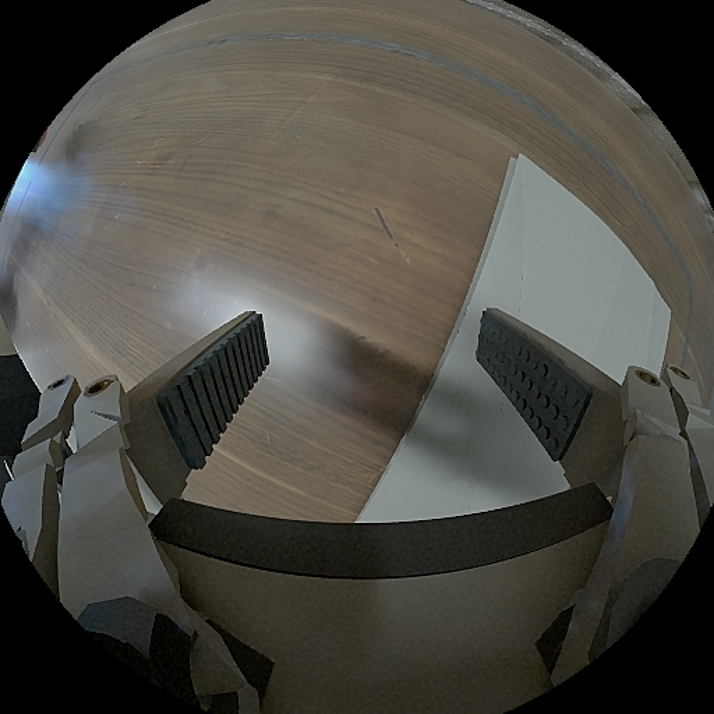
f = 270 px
distance camera the point at (223,568)
Reply in plain English.
It's about 14 mm away.

What's the distance to the point at (640,262) from the camera position? Reply in plain English.
Approximately 133 mm.

Compute the depth of the point at (419,188) in camera coordinates. Reply in plain English.
It's roughly 134 mm from the lens.

Determine the distance from the point at (399,508) to the point at (221,485). Reply in plain English.
It's about 121 mm.

How far off is the point at (221,485) from whoever took this picture? Reply in plain English.
I'd say 152 mm.

